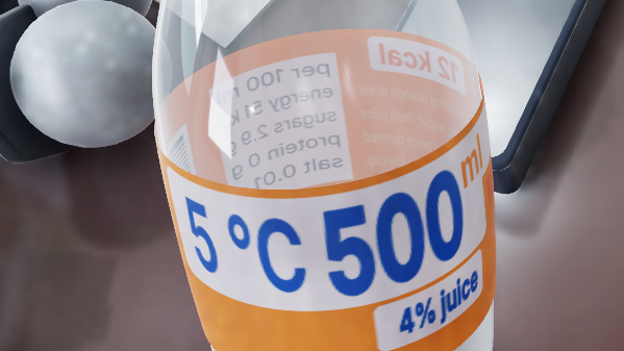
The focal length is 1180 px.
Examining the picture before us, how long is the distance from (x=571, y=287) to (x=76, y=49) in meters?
0.187

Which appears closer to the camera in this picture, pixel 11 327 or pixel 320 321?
pixel 320 321

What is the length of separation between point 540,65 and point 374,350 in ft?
0.639

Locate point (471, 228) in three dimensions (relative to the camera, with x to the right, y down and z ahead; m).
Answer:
(0.030, 0.010, 0.220)

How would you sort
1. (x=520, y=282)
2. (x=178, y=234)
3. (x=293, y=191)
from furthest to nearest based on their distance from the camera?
(x=520, y=282) → (x=178, y=234) → (x=293, y=191)

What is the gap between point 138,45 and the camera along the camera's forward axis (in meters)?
0.419

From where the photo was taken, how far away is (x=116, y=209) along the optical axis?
0.445 m

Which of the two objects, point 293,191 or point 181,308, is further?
point 181,308

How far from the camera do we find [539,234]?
0.382 m

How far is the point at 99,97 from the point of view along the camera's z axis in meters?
0.414

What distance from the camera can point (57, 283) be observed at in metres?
0.436

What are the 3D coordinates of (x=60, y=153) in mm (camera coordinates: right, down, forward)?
(-97, -9, 461)

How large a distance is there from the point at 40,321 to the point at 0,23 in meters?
0.109

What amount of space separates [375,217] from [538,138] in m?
0.202

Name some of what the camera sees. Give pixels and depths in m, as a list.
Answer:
- grey ball-ended rod (98, 63): 0.411 m
- clear bottle (365, 276): 0.210 m

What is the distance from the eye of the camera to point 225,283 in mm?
220

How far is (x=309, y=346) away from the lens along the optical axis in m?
0.219

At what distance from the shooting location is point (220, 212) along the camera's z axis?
8.26 inches
